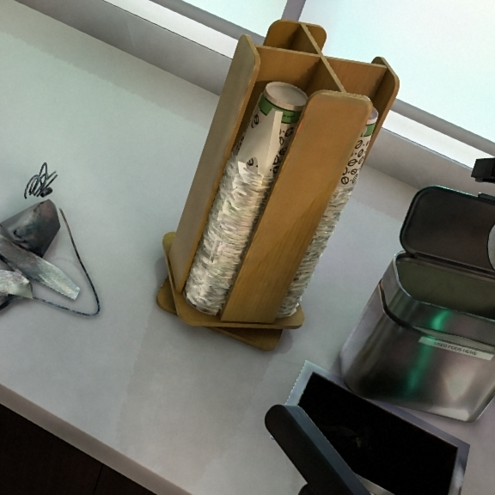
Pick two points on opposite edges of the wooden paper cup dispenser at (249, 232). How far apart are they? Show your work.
Physical size ≈ 46.1 cm
Endpoints: (210, 329), (323, 55)
Size in the image = √((323 − 210)² + (329 − 55)²) = 296 px
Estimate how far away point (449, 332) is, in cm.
114.4
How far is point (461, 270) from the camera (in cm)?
120.4
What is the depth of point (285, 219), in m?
1.127
